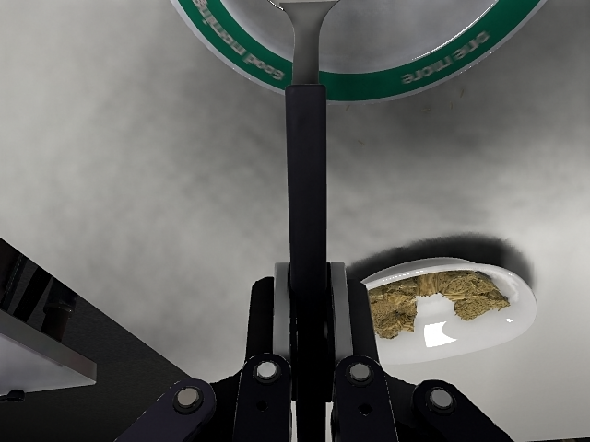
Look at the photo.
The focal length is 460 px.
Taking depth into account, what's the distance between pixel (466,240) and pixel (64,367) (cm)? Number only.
52.1

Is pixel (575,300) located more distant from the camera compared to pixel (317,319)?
yes

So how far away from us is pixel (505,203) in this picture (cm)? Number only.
37.3

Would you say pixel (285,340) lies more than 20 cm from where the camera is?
no

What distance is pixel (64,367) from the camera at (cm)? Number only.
59.6

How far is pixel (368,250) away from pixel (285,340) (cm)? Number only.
31.3

